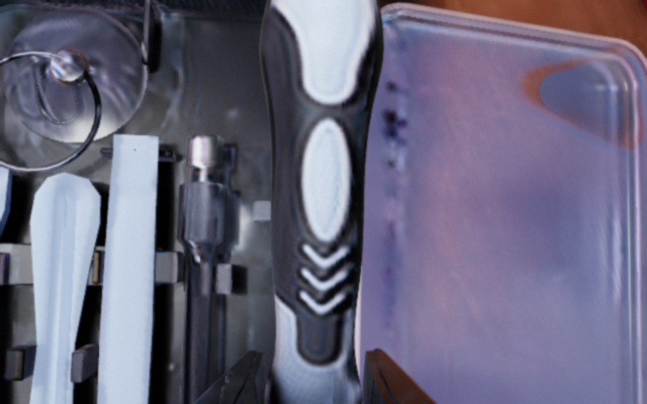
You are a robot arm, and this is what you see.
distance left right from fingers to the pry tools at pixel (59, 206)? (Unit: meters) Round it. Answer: Left 0.05 m.
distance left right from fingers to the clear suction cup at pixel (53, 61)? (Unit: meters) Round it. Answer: Left 0.06 m.
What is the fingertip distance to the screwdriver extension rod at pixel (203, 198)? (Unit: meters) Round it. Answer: 0.05 m.
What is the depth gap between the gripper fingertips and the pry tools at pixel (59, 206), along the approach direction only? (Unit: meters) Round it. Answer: 0.04 m.
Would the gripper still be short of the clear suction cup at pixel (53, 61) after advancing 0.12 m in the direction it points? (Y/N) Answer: N.
